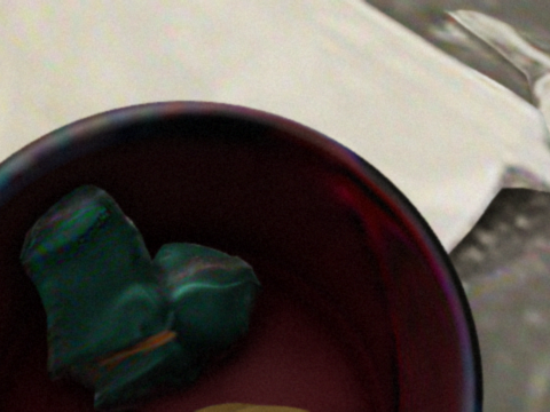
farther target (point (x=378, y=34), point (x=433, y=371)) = point (x=378, y=34)
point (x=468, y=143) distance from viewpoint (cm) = 37
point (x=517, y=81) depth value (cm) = 39
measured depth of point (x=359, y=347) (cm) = 35
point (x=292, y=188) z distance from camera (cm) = 32
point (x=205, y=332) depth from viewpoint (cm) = 34
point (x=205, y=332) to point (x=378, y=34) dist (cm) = 8
